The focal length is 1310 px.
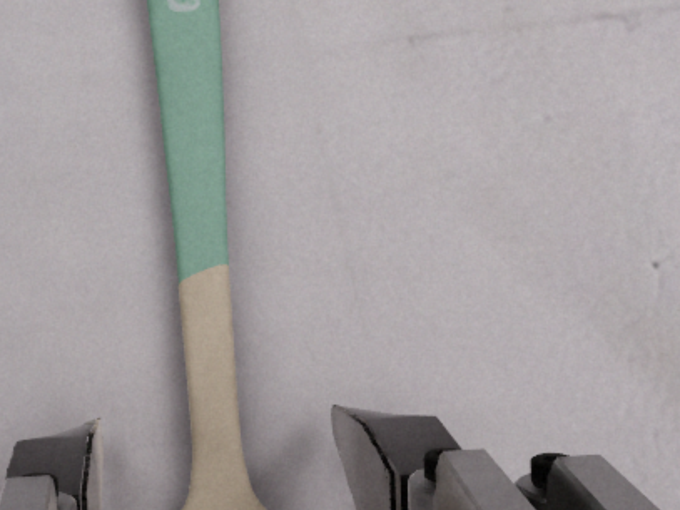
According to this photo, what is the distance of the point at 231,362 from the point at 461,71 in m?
0.086

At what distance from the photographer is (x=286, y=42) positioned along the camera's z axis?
28.4 centimetres

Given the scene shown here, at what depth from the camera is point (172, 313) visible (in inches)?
9.92

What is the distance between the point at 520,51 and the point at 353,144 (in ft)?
0.146

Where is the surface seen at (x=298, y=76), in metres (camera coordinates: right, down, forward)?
(-0.009, -0.038, 0.280)

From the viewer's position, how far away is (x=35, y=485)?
15.2 centimetres

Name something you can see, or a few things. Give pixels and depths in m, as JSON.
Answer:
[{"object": "green handled basting brush", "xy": [184, 87], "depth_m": 0.267}]

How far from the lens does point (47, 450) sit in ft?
0.626

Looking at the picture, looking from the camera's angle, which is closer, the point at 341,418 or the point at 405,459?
the point at 405,459

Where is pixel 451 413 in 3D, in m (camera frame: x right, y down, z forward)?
(0.020, 0.029, 0.248)

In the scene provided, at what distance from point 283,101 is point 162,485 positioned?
0.087 m

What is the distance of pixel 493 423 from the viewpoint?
0.248 meters

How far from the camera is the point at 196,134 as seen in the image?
0.262 meters

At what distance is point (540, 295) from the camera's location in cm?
26.1

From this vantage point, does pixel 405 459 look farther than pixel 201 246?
No

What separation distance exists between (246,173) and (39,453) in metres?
0.094

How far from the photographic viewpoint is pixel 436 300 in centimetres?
25.9
